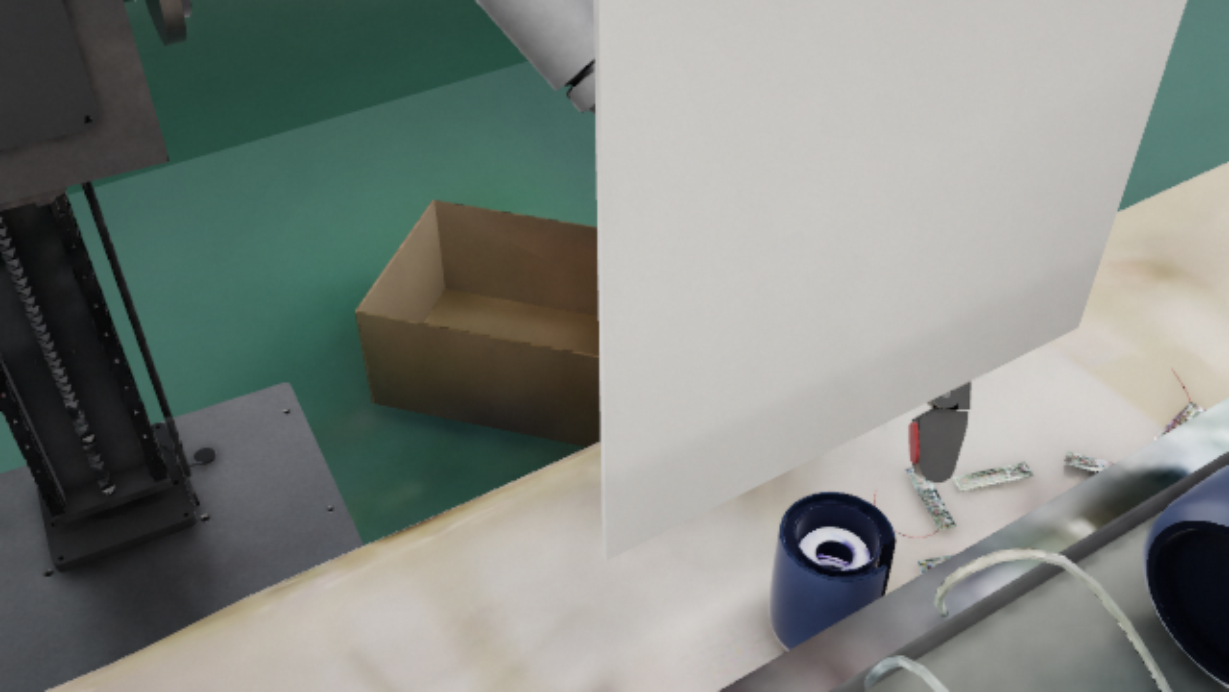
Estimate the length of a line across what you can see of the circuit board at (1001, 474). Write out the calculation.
True size ≈ 7.2 cm
Edge pixels: (956, 484), (1029, 469)
Size in pixels = √((1029 - 956)² + (484 - 469)²) = 75 px
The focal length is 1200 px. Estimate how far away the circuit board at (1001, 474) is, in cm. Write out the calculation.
Distance from the camera = focal length · true size / size in pixels = 1200 · 7.2 / 75 = 115.2 cm
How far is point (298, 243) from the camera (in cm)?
261.2
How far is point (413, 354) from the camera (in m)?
2.114
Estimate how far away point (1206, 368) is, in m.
1.217
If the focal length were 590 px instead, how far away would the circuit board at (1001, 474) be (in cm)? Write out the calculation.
Distance from the camera = focal length · true size / size in pixels = 590 · 7.2 / 75 = 56.6 cm
